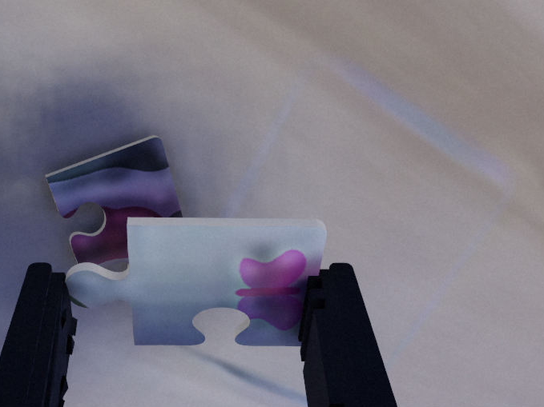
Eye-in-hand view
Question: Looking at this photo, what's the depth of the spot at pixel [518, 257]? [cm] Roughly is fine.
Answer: 26 centimeters

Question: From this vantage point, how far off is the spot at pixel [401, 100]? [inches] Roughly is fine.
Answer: 8 inches

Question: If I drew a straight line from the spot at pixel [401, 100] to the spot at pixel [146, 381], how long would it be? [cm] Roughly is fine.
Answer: 11 centimeters

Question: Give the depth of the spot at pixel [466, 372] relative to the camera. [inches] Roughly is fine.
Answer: 11 inches

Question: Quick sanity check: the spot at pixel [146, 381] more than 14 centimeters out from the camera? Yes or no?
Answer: yes

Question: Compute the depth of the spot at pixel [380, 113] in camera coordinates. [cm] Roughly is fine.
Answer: 21 centimeters

